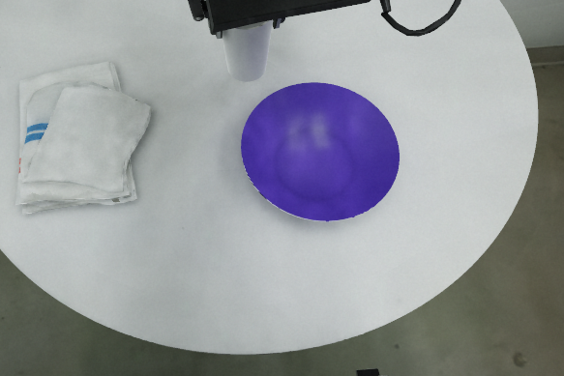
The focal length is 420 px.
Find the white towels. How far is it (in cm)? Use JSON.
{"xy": [108, 78], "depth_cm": 63.5}
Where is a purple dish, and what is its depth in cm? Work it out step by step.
Position in the image: (328, 151)
Endpoints: (241, 151), (399, 151)
Size in the image = 399 - 241 = 158 px
Physical size: about 20.2 cm
Depth = focal length * physical size / size in the image = 420 * 20.2 / 158 = 53.7 cm
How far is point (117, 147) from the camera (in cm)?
57.0
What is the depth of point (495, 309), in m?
1.184
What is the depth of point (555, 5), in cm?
132.6
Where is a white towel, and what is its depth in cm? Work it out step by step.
Position in the image: (86, 137)
Endpoints: (27, 128), (139, 141)
Size in the image = sqrt((139 - 27)^2 + (141 - 128)^2) = 113 px
Physical size: about 15.6 cm
Depth = focal length * physical size / size in the image = 420 * 15.6 / 113 = 58.0 cm
